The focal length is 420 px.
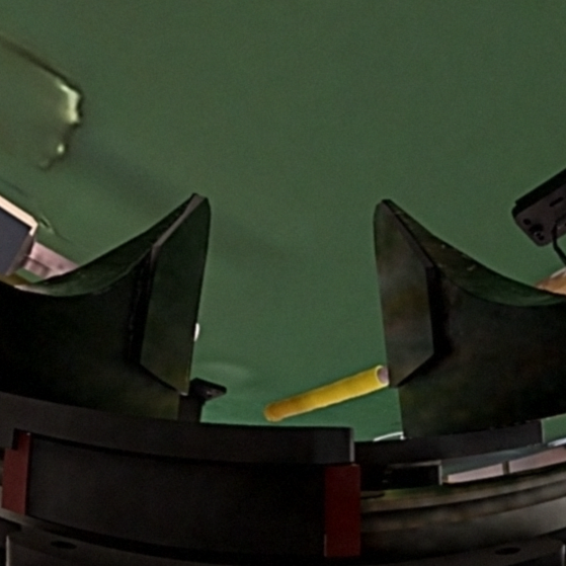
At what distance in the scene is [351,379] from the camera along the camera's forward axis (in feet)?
2.288

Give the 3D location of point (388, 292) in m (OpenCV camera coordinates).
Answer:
(0.033, 0.003, 0.130)

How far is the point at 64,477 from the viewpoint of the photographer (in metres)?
0.031

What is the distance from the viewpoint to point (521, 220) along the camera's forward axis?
0.348 metres

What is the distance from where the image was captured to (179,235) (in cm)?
11.1

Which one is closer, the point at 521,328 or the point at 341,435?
the point at 341,435

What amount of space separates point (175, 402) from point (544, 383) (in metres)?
0.104

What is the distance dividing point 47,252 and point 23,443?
48.1cm

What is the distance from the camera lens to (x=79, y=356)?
0.209ft

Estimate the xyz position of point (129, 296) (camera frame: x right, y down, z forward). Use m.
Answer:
(-0.032, 0.003, 0.085)

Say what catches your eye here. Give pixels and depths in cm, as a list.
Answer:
- yellow cylindrical grip [293, 406]: 79.7 cm

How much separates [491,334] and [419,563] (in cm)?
4.3

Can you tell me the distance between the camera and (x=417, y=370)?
10.3 cm

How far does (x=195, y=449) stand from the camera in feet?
0.101

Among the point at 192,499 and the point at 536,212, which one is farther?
the point at 536,212

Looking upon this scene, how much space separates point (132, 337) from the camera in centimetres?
8.8

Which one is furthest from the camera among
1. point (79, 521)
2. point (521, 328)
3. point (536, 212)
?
point (536, 212)

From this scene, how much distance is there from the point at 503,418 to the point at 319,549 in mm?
44
